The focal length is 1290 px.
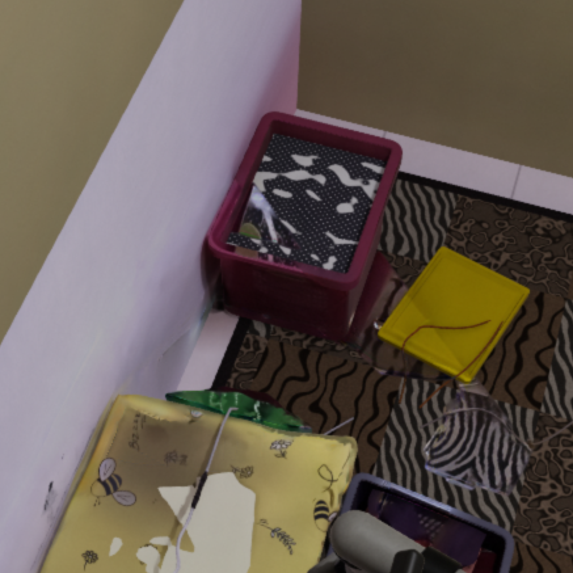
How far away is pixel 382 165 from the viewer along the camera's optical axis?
3554 millimetres

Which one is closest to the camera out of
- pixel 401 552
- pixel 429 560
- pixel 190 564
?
pixel 401 552

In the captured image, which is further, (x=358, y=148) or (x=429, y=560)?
(x=358, y=148)

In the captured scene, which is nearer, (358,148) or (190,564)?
(190,564)

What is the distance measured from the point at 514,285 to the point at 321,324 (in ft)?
1.938

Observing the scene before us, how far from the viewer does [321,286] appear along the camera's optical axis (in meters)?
3.332

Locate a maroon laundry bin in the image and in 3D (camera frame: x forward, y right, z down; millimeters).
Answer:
[266, 279], at (3385, -51, -16)

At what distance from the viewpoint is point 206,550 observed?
260.7cm

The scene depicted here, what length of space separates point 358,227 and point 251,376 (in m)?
0.491

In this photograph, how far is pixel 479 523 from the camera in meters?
2.947

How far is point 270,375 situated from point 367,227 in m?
0.478

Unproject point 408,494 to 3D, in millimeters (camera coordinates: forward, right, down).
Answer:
(2989, 286, 488)

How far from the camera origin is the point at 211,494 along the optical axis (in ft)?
8.793

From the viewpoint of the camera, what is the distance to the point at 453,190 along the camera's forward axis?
12.753ft

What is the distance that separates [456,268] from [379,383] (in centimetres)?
45.5

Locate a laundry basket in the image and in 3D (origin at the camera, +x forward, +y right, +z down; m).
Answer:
(359, 487), at (3.033, 0.174, 0.476)

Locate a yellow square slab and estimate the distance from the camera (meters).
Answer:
(480, 290), 3.638 meters

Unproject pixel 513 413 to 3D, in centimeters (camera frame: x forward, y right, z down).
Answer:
(340.7, 60.6, 33.8)

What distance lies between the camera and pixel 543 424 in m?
3.389

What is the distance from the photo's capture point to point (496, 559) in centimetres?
296.4
